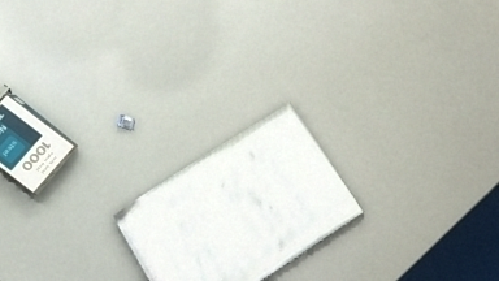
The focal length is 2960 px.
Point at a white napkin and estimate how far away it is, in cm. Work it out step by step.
Position in the image: (295, 198)
Endpoints: (146, 275), (326, 155)
Apparent size = √((326 - 146)² + (275 - 155)²) = 216 px
Physical size ≈ 21.6 cm
Distance from the camera = focal length · physical size / apparent size = 2960 · 21.6 / 216 = 296.0 cm
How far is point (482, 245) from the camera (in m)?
3.178
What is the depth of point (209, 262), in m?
2.864
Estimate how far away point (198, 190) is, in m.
2.894
